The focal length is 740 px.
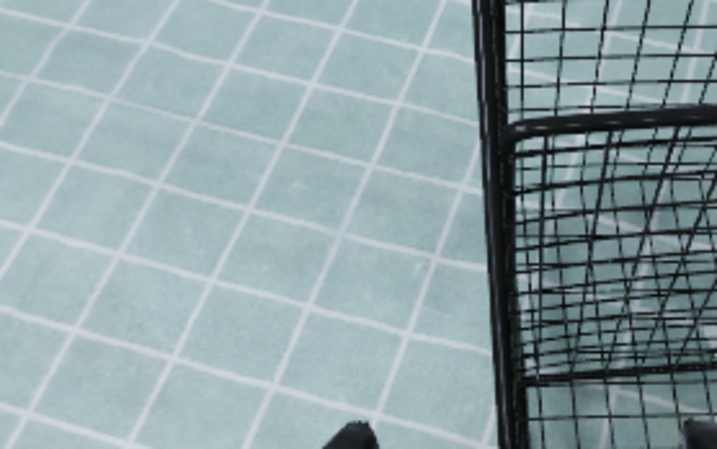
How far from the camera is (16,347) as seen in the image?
0.367 metres

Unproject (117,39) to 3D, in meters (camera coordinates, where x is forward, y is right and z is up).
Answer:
(0.449, -0.121, 0.097)

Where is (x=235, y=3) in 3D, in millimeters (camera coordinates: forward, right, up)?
(450, -61, 120)

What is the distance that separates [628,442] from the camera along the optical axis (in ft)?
0.934

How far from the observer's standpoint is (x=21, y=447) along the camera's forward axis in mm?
342

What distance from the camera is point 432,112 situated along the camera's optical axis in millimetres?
387

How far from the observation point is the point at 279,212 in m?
0.375

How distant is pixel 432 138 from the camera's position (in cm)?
38.0

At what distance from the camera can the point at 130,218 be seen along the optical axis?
0.389 metres

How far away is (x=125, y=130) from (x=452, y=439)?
0.761 ft

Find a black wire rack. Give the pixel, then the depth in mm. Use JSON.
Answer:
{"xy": [486, 24], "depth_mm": 139}

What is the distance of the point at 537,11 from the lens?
0.408 m
